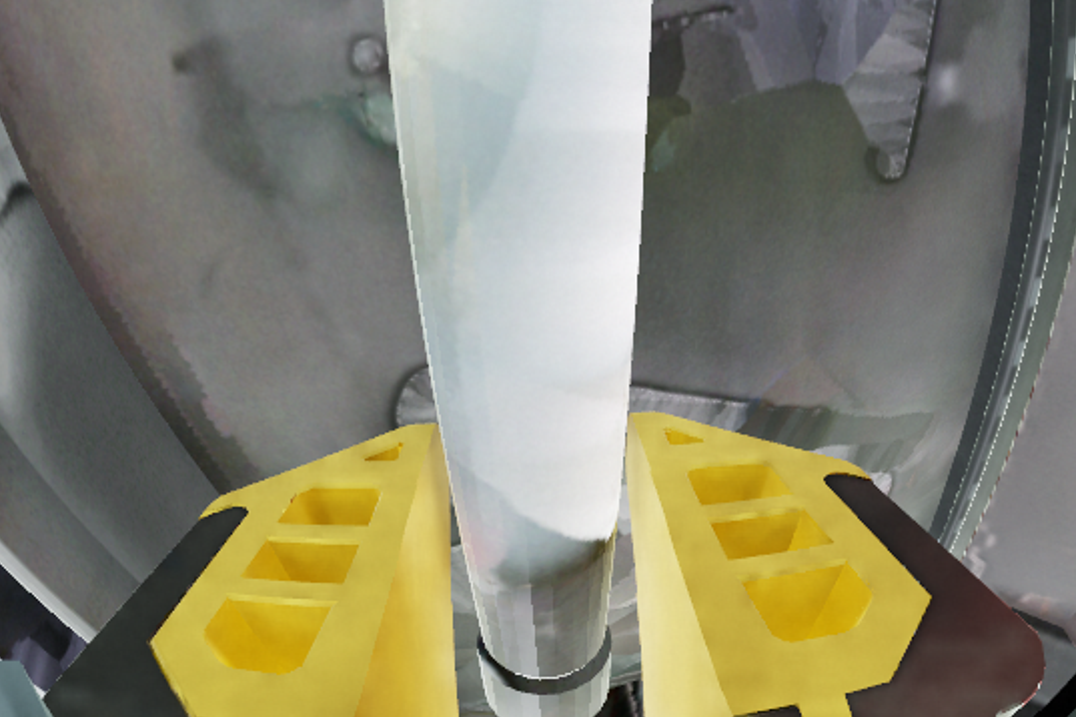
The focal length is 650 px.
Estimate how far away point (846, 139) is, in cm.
13.0
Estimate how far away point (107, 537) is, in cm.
8.8
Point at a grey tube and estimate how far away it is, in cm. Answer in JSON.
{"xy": [481, 55], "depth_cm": 6.8}
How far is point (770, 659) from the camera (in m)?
0.041
